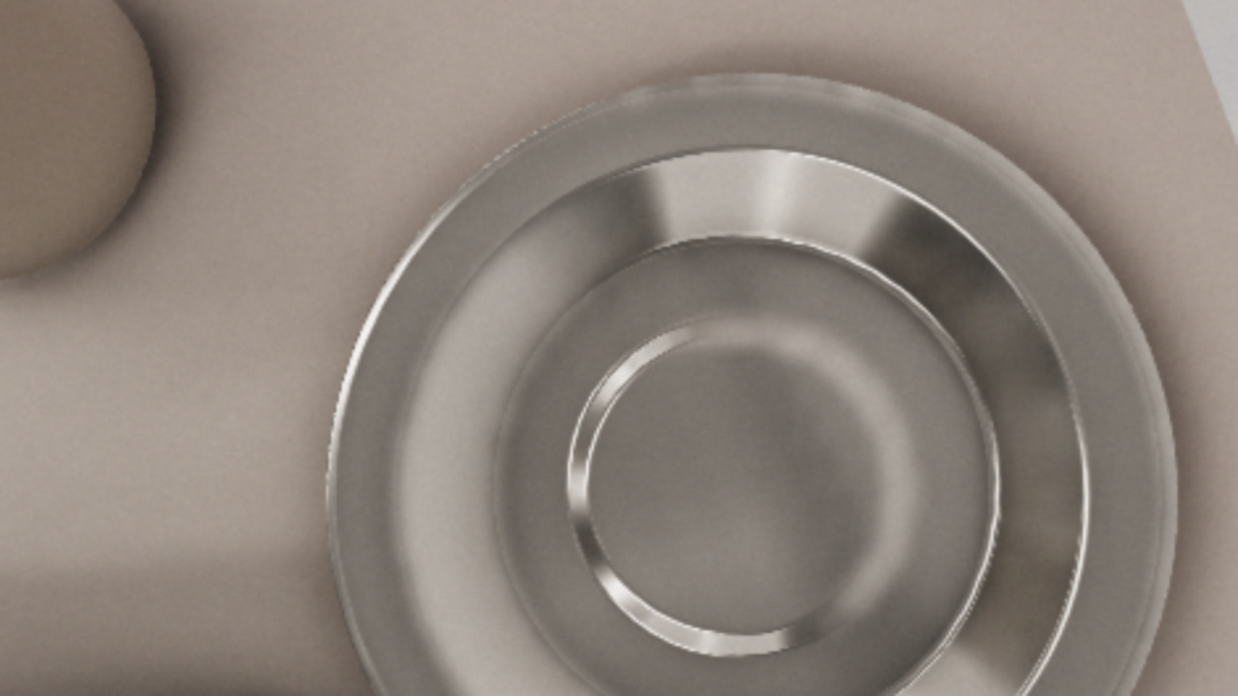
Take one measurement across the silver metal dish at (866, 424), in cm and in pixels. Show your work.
Real size ≈ 13.6 cm
Opposite edges: (325, 499), (1176, 499)
Size in the image = 1176 - 325 = 851 px
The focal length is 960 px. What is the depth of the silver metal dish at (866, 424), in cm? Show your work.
Depth = focal length * real size / size in the image = 960 * 13.6 / 851 = 15.3 cm
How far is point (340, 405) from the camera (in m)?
0.16
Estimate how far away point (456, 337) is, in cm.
16.5
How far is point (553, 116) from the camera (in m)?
0.18
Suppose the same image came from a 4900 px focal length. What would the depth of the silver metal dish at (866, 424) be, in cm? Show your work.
Depth = focal length * real size / size in the image = 4900 * 13.6 / 851 = 78.3 cm
